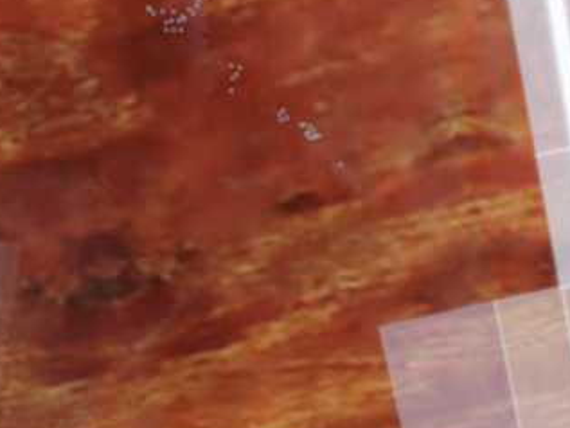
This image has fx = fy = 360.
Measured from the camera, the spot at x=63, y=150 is 16.7 centimeters away.
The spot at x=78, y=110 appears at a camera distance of 16.3 centimeters.
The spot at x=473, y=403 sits 16.8 centimeters from the camera.
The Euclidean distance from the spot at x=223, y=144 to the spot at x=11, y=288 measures 11.8 centimeters.
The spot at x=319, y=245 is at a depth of 16.3 centimeters.
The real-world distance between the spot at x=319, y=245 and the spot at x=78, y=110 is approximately 12.0 centimeters.
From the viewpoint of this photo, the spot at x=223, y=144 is 15.9 centimeters away.
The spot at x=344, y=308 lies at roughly 16.7 centimeters from the camera.
